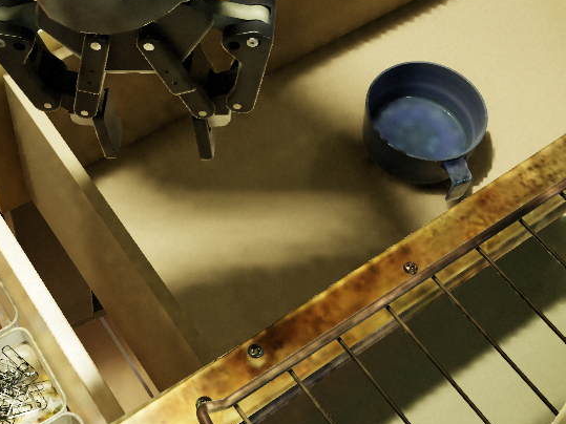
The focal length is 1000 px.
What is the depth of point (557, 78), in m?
0.970
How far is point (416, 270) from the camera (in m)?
0.514
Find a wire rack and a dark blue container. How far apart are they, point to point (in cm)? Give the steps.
Wire rack: at (314, 346), depth ~ 40.8 cm
Dark blue container: at (411, 124), depth ~ 92.4 cm
Offset in the image plane ~ 18.0 cm
Depth offset = 92.4 - 40.8 = 51.6 cm
Total distance = sqrt(offset in the image plane**2 + depth offset**2) = sqrt(18.0**2 + 51.6**2) = 54.6 cm
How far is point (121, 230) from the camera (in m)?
0.675
